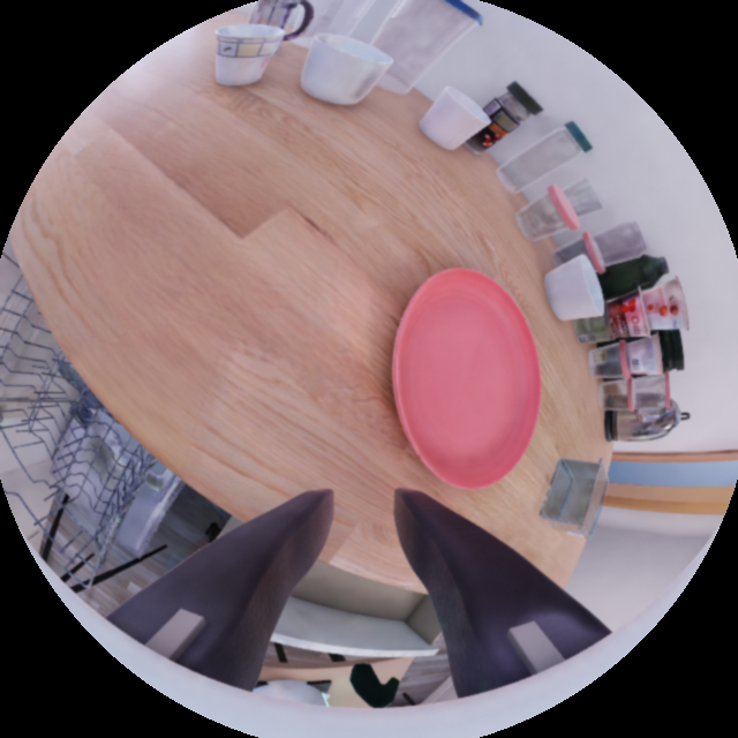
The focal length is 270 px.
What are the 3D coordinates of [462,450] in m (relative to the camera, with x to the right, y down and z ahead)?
(0.085, 0.073, 0.222)

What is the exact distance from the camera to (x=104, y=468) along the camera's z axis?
1.535ft

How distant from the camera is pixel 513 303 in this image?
24.7cm

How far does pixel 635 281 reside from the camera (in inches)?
11.72

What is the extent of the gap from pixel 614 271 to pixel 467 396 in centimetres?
45.2

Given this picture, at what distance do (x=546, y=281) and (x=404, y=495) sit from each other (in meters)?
0.423

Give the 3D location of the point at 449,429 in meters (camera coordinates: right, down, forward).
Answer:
(0.069, 0.052, 0.217)

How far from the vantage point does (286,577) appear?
0.175 ft

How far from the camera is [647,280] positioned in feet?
0.905

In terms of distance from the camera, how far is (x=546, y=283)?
349mm

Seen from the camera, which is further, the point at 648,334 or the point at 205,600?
the point at 648,334

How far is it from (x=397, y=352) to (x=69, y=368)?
1.992 ft

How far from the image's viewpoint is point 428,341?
216mm

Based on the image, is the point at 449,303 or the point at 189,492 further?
the point at 189,492

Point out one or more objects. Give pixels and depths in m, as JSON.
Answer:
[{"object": "white cup", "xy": [452, 117], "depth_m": 0.230}, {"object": "clear plastic container", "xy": [571, 510], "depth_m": 0.251}, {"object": "wide white container", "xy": [356, 69], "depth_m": 0.158}, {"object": "red plate", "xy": [454, 349], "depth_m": 0.231}, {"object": "oatmeal tub", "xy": [656, 299], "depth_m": 0.235}]

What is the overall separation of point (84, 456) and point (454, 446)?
3.205 feet

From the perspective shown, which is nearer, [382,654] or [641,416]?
[382,654]

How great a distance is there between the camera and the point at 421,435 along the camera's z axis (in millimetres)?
202
